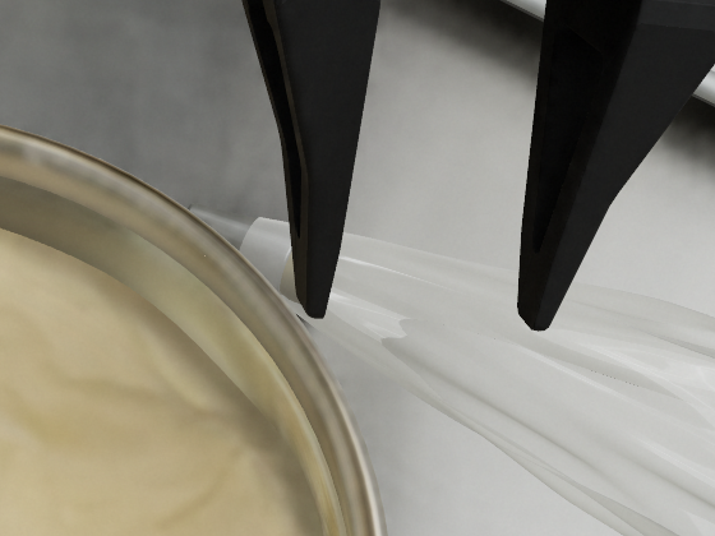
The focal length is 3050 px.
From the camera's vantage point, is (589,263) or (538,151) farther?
(589,263)

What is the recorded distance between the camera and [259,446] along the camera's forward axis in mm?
661

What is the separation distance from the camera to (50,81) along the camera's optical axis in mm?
826

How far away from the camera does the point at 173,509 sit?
0.65 meters

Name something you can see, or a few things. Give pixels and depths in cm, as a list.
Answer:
- steel mixing bowl (91, 223): 67.4 cm

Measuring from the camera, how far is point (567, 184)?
23.62 inches

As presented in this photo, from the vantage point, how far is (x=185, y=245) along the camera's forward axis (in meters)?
0.66

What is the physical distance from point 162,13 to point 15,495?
0.773 feet

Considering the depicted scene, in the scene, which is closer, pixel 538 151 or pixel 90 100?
pixel 538 151

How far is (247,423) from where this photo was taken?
2.188 feet

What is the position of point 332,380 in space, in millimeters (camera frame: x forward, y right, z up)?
(639, -5, -24)

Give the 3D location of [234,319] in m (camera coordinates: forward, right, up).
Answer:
(0.659, -0.027, -0.011)

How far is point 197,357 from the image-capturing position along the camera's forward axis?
677 mm

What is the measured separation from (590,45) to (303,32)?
0.285ft

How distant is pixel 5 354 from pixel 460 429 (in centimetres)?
14.8

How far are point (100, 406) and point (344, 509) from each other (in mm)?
68

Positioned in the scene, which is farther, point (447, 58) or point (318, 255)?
point (447, 58)

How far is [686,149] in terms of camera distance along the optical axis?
2.683ft
